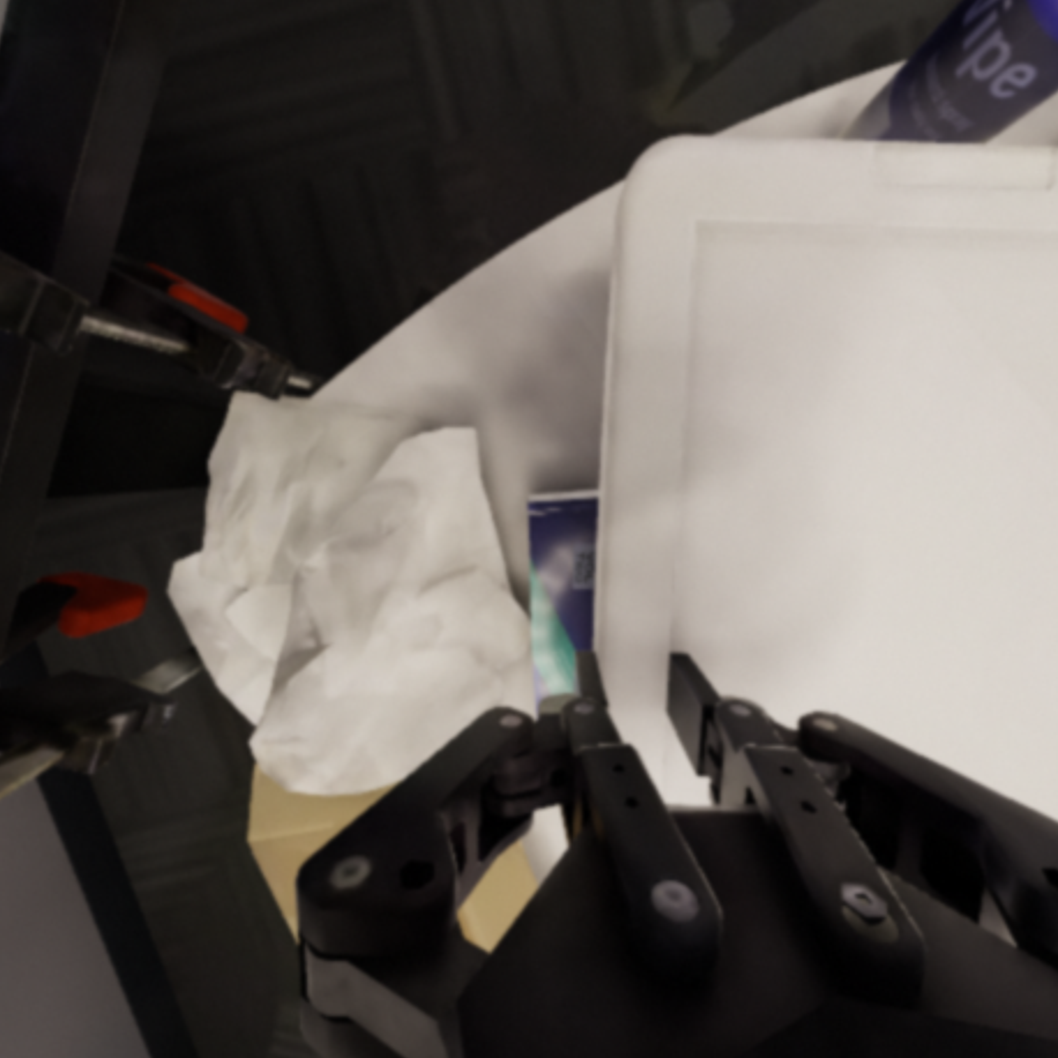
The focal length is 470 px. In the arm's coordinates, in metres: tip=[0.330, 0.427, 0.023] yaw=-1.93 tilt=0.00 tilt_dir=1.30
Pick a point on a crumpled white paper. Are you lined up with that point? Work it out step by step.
Crumpled white paper: at (398, 555)
Where the gripper would land: (597, 594)
Error right in the image ≈ -0.122 m
Error up in the image ≈ 0.013 m
Image right, in the arm's axes = (cos(yaw), sin(yaw)) = (cos(-1.93), sin(-1.93)) = (-0.352, -0.936)
Image up, in the arm's axes = (-sin(yaw), cos(yaw)) = (0.936, -0.352)
Move = error right · image right + error up · image up = -0.122 · (-0.352, -0.936) + 0.013 · (0.936, -0.352) = (0.055, 0.110) m
New position = tip + move = (0.330, 0.427) + (0.055, 0.110) = (0.385, 0.537) m
Length of the move = √(0.055² + 0.110²) = 0.123 m
Lined up (within 0.02 m)? 0.123 ≥ 0.02, so no
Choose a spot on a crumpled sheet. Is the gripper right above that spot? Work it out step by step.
Crumpled sheet: at (243, 675)
Where the gripper would land: (597, 594)
Error right in the image ≈ -0.228 m
Error up in the image ≈ -0.072 m
Image right, in the arm's axes = (cos(yaw), sin(yaw)) = (cos(-1.93), sin(-1.93)) = (-0.352, -0.936)
Image up, in the arm's axes = (-sin(yaw), cos(yaw)) = (0.936, -0.352)
Move = error right · image right + error up · image up = -0.228 · (-0.352, -0.936) + (-0.072) · (0.936, -0.352) = (0.013, 0.239) m
New position = tip + move = (0.330, 0.427) + (0.013, 0.239) = (0.343, 0.666) m
Length of the move = √(0.013² + 0.239²) = 0.239 m
Lined up (within 0.02 m)? 0.239 ≥ 0.02, so no
